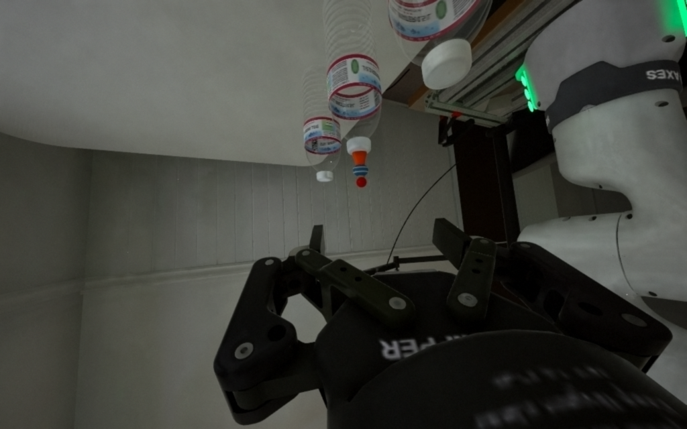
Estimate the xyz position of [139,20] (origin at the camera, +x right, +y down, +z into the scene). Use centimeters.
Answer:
(-26.5, -25.2, 26.8)

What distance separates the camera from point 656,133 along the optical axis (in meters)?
0.24

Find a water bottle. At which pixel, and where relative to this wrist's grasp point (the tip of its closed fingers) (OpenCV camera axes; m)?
[342, 32], offset (-0.028, -0.210, 0.055)

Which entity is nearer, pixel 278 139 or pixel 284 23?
pixel 284 23

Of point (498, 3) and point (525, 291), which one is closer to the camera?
point (525, 291)

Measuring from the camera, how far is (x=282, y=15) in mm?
273

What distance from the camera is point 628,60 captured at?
253mm

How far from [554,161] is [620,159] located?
0.46m

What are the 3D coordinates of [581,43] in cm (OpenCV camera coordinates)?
(32.1, -23.1, 27.9)

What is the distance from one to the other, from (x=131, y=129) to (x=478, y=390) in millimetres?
764

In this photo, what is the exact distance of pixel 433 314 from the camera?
0.07 m

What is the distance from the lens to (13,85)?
0.36 meters

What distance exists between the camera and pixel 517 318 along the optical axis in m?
0.07

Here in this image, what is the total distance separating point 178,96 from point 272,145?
10.17 inches

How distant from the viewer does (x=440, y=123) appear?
22.80 inches

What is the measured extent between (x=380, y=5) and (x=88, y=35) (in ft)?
1.30

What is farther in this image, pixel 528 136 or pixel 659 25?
pixel 528 136

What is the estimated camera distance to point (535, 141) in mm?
551
